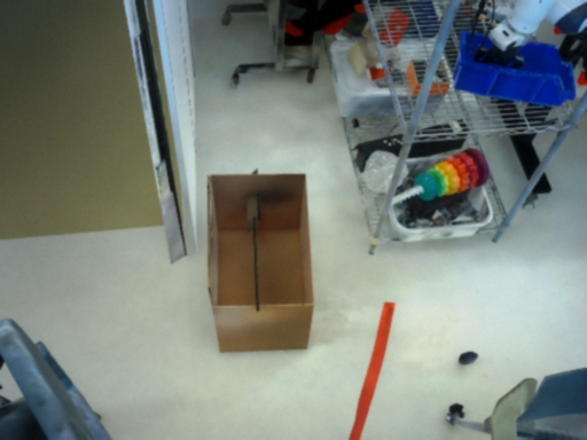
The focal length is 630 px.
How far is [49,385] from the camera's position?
1165 mm

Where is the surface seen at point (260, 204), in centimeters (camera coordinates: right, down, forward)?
(-11.0, -5.2, 214.0)

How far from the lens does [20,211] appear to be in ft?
7.98

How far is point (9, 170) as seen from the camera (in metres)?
2.53

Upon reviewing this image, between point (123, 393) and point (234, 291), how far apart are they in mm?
493

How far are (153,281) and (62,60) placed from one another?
1.22 metres

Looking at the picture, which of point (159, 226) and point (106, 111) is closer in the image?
point (159, 226)

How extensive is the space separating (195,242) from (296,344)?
0.53m

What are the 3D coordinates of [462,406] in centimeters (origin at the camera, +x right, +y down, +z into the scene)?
(55.1, 60.7, 206.2)

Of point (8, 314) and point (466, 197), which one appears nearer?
point (8, 314)

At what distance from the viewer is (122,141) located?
264.2cm

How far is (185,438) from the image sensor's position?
6.638 feet

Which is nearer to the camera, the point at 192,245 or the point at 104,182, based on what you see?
the point at 192,245

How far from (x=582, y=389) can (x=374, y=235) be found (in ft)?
3.22

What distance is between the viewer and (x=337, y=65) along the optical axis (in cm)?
255.2

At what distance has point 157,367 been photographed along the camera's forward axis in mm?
2141

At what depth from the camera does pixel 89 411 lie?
1590 mm
